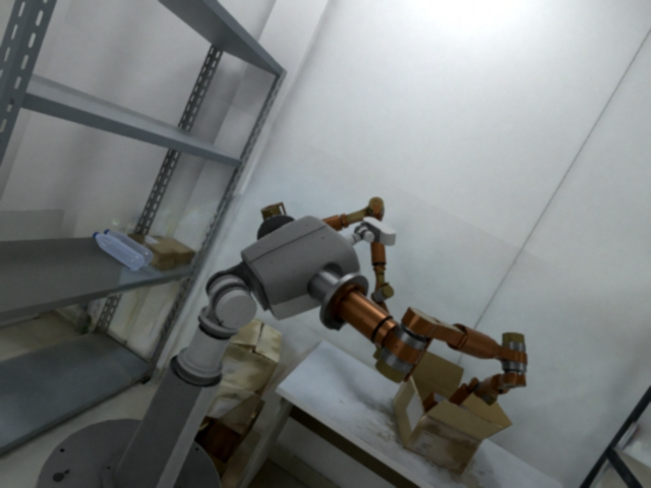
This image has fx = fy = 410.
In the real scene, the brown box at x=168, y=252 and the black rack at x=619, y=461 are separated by 2.09 m, point to point.
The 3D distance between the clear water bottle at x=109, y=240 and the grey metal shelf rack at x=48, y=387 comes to 0.69 m.
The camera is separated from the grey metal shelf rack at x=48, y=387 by 1.77 m.
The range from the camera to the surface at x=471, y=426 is 1.40 m.
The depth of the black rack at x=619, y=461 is 1.58 m.
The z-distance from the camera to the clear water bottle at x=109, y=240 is 1.81 m.
